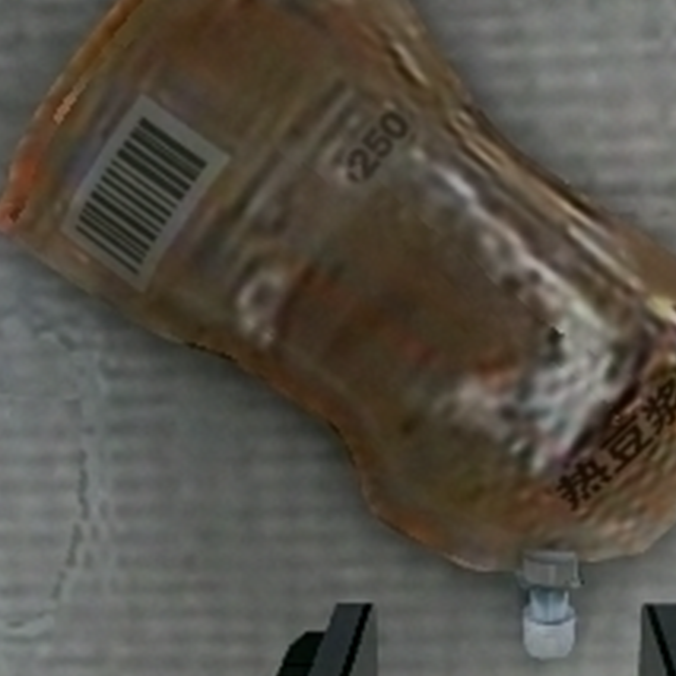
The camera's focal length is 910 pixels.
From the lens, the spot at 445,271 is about 20.3 cm away.
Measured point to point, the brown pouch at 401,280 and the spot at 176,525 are 10.7 cm apart.
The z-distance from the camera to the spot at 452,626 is 25.9 cm.
